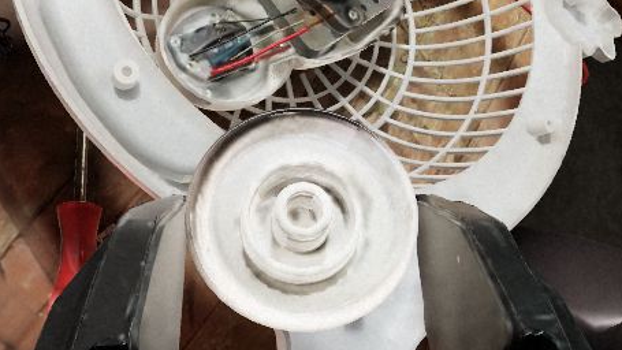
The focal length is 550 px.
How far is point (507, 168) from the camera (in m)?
0.21
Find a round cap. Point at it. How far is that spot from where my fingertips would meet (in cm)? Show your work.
Where the fingertips would meet: at (300, 201), depth ≈ 11.3 cm
Round cap: at (267, 234), depth ≈ 11.2 cm
Ahead = object depth - fingertip depth = 11.2 - 11.3 = -0.1 cm
Right of the fingertips ≈ -0.7 cm
Down from the fingertips ≈ 0.7 cm
Distance = √(ahead² + right² + down²) = √((-0.1)² + (-0.7)² + 0.7²) = 1.0 cm
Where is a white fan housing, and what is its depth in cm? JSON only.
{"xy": [265, 8], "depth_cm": 26.0}
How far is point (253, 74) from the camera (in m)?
0.25
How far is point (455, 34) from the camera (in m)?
0.33
